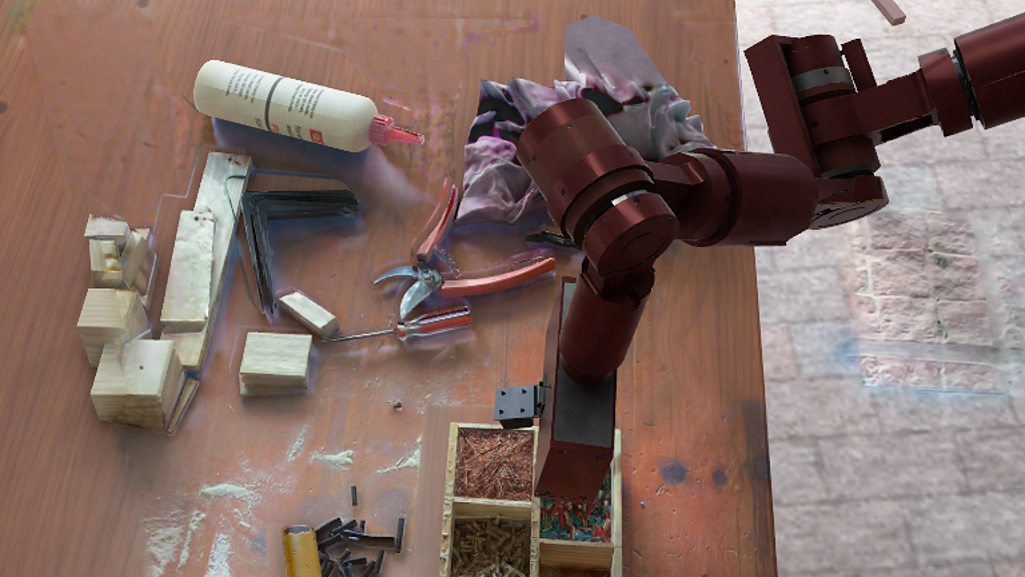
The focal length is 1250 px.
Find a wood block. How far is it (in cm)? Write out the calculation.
Pixel: (134, 375)
Opposite edges: (129, 425), (147, 340)
Size in the image = sqrt((147 - 129)**2 + (425 - 340)**2) = 87 px
Physical size ~ 7.8 cm
Depth = focal length * physical size / size in the image = 1250 * 7.8 / 87 = 112.1 cm
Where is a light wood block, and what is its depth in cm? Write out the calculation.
Pixel: (283, 371)
Opposite edges: (241, 364), (309, 364)
Size in the image = 309 - 241 = 68 px
Physical size ~ 6.1 cm
Depth = focal length * physical size / size in the image = 1250 * 6.1 / 68 = 112.1 cm
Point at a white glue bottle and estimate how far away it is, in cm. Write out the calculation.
Pixel: (256, 108)
Opposite edges: (195, 83), (369, 127)
Size in the image = sqrt((369 - 195)**2 + (127 - 83)**2) = 179 px
Physical size ~ 19.0 cm
Depth = focal length * physical size / size in the image = 1250 * 19.0 / 179 = 132.7 cm
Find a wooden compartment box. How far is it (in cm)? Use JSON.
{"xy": [547, 561], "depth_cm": 101.2}
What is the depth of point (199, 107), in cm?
130.0
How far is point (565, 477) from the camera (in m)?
0.851
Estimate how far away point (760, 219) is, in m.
0.834
